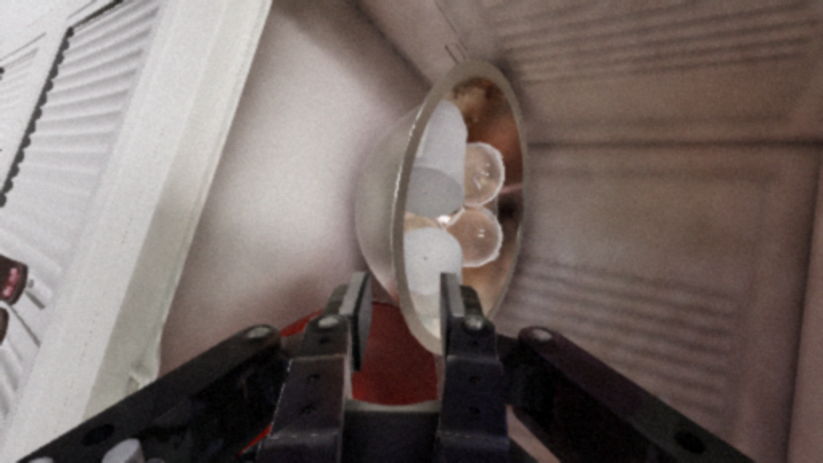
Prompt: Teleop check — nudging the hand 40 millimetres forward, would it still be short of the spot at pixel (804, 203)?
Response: yes

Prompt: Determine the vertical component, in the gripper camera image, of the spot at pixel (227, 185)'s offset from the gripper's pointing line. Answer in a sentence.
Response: In tool coordinates, the vertical delta from the gripper's pointing axis to the spot at pixel (227, 185) is 39 millimetres up.

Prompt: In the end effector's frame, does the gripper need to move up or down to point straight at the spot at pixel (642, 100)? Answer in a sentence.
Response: For pointing at the spot at pixel (642, 100), the required vertical shift in the tool frame is up.

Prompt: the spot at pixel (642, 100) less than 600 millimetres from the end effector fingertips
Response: yes

